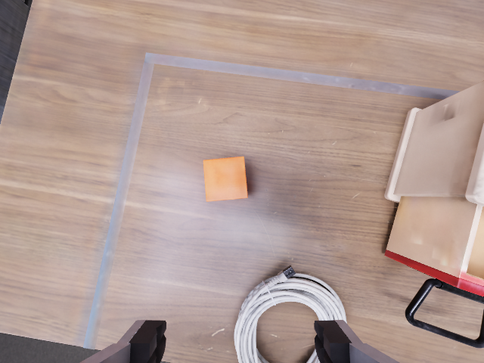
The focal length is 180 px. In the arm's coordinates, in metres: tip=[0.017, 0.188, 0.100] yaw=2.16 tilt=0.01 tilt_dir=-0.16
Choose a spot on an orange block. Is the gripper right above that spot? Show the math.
Orange block: pixel (232, 178)
Going straight down, the gripper lands at: (242, 241)
Error right in the picture ≈ -0.013 m
Error up in the picture ≈ 0.093 m
Picture right, in the arm's axes = (cos(yaw), sin(yaw)) = (cos(2.16), sin(2.16)) = (-0.556, 0.831)
Picture up, in the arm's axes = (-sin(yaw), cos(yaw)) = (-0.831, -0.556)
Move = error right * picture right + error up * picture up = -0.013 * (-0.556, 0.831) + 0.093 * (-0.831, -0.556) = (-0.070, -0.063) m
New position = tip + move = (0.017, 0.188) + (-0.070, -0.063) = (-0.053, 0.125) m
Length of the move = sqrt((-0.070)^2 + (-0.063)^2) = 0.094 m
Lined up (within 0.02 m)? 0.094 >= 0.02, so no
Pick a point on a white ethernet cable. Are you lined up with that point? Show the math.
White ethernet cable: pixel (252, 308)
Going straight down, the gripper lands at: (242, 241)
Error right in the picture ≈ 0.013 m
Error up in the picture ≈ -0.086 m
Picture right, in the arm's axes = (cos(yaw), sin(yaw)) = (cos(2.16), sin(2.16)) = (-0.556, 0.831)
Picture up, in the arm's axes = (-sin(yaw), cos(yaw)) = (-0.831, -0.556)
Move = error right * picture right + error up * picture up = 0.013 * (-0.556, 0.831) + (-0.086) * (-0.831, -0.556) = (0.064, 0.059) m
New position = tip + move = (0.017, 0.188) + (0.064, 0.059) = (0.081, 0.247) m
Length of the move = sqrt(0.064^2 + 0.059^2) = 0.087 m
Lined up (within 0.02 m)? 0.087 >= 0.02, so no
